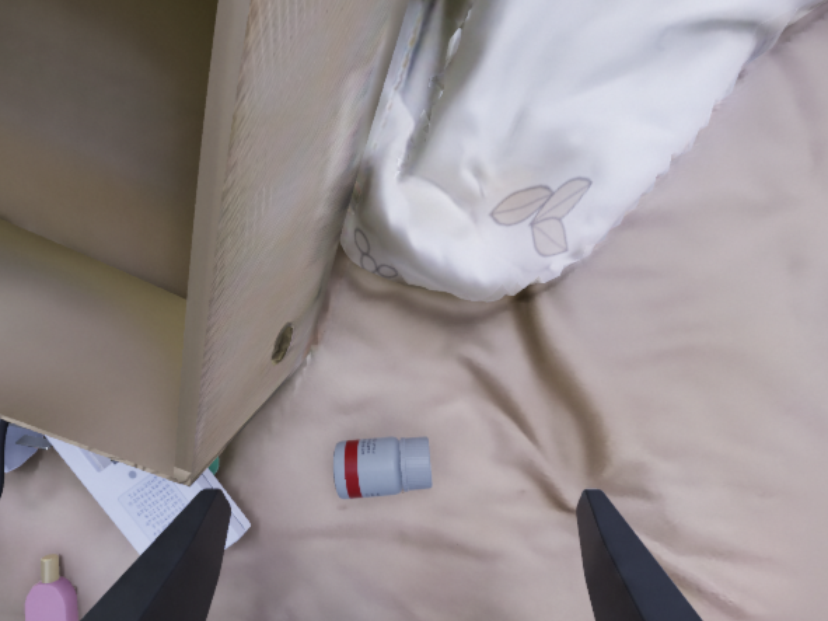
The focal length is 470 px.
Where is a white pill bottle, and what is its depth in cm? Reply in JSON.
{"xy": [366, 470], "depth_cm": 22.7}
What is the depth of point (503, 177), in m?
0.193
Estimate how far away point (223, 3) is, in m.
0.088
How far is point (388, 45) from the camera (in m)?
0.164
